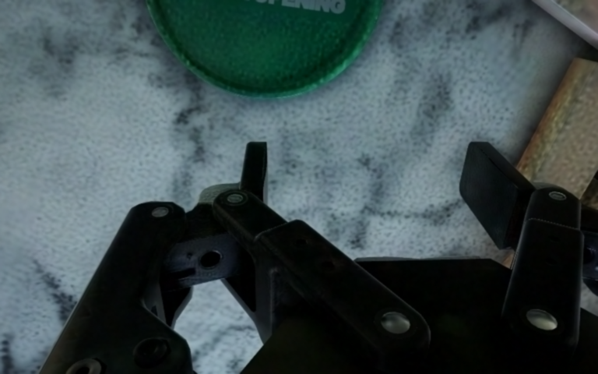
Give the depth of the spot at (380, 71) relative to the camera. Answer: That's 0.182 meters.
does the spot at (26, 366) exceed 0.4 meters in distance from the camera Answer: no
The spot at (258, 131) or the spot at (483, 353), farther from camera? Answer: That's the spot at (258, 131).
What is the distance between the camera and the spot at (387, 97)? Answer: It's about 0.186 meters away.
